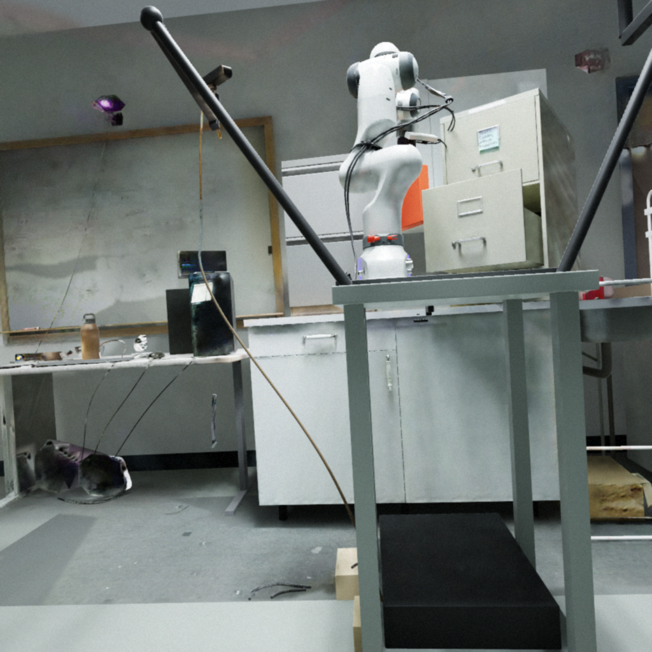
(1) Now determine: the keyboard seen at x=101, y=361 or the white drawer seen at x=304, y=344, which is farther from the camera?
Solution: The keyboard.
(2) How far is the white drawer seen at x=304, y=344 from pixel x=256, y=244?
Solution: 1.16 m.
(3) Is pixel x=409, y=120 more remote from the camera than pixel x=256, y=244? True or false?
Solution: False.
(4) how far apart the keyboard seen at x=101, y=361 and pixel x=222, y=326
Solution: 0.59 m.
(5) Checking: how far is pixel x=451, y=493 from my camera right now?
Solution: 1.95 m.
